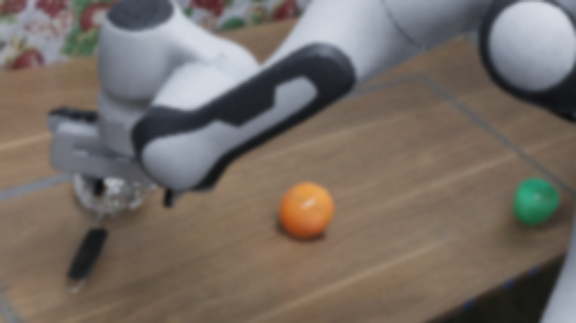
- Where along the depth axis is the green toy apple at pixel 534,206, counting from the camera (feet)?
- 5.3 ft
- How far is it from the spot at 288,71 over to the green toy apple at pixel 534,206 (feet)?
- 2.8 ft
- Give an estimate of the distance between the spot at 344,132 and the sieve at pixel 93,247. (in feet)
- 1.9 ft
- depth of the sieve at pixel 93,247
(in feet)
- 4.2 ft
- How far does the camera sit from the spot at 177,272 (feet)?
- 4.4 ft
